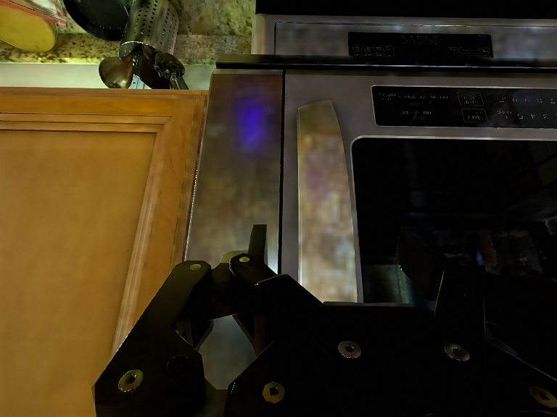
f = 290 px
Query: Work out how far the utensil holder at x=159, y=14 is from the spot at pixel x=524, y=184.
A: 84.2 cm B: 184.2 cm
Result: A: 84.2 cm
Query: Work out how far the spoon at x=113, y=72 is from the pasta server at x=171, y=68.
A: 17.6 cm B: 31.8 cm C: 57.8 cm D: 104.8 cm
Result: A: 17.6 cm
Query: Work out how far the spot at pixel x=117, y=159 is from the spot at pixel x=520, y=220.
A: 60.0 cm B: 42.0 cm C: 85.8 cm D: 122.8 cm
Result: B: 42.0 cm
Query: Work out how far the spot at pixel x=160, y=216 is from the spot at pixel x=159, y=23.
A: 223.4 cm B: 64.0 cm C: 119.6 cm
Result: B: 64.0 cm
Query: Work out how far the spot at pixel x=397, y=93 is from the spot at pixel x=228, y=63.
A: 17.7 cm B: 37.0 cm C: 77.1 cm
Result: A: 17.7 cm
